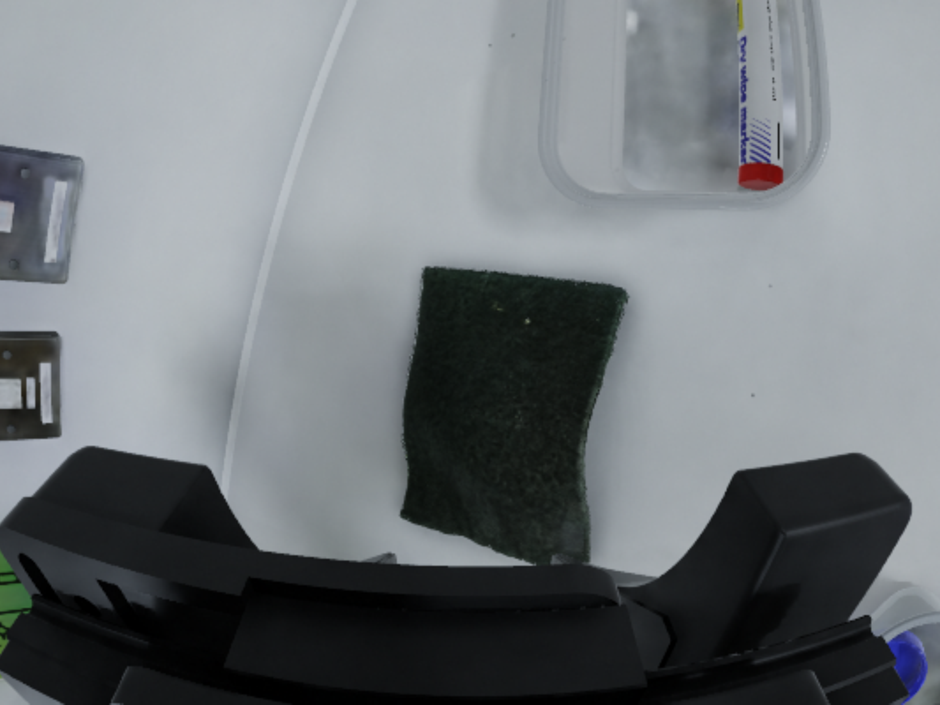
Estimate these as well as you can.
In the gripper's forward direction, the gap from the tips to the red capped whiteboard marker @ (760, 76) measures 85 mm.
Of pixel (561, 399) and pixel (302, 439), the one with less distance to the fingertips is pixel (561, 399).
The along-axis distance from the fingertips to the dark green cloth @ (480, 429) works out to 100 mm.
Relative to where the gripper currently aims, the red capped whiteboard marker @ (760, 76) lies 114 mm to the right and 146 mm up.
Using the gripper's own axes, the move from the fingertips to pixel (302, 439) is 129 mm to the left, 99 mm down and 198 mm forward.
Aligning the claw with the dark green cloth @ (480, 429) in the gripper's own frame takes 3 mm to the right and 18 mm down.
